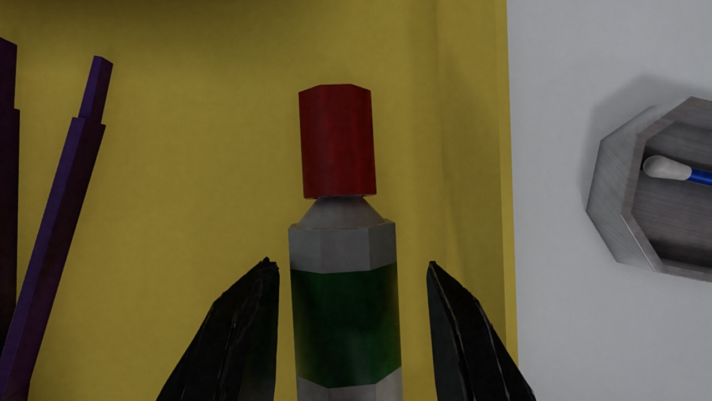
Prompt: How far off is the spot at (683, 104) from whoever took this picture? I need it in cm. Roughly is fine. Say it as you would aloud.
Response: fourteen centimetres

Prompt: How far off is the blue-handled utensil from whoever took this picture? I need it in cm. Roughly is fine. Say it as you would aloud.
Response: fourteen centimetres

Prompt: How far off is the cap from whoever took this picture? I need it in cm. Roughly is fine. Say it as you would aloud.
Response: eleven centimetres

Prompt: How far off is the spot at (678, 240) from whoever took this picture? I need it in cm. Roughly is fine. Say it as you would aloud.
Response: fifteen centimetres

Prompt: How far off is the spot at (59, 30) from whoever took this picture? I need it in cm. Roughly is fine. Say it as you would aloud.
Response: thirteen centimetres

